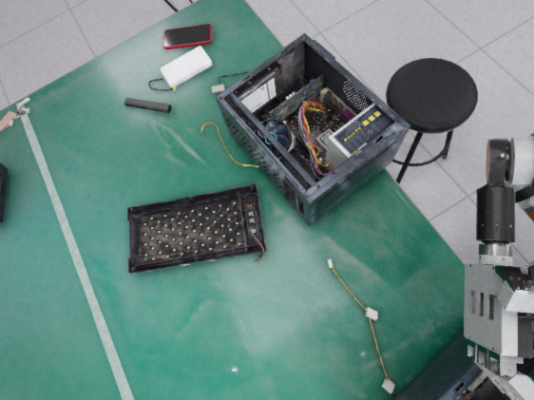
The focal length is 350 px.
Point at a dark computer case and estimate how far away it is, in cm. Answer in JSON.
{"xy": [329, 164], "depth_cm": 87.3}
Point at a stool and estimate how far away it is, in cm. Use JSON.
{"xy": [448, 90], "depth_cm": 128.8}
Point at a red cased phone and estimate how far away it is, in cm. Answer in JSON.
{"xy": [185, 39], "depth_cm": 113.9}
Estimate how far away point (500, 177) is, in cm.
50.2
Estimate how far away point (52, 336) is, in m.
0.89
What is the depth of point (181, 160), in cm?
100.8
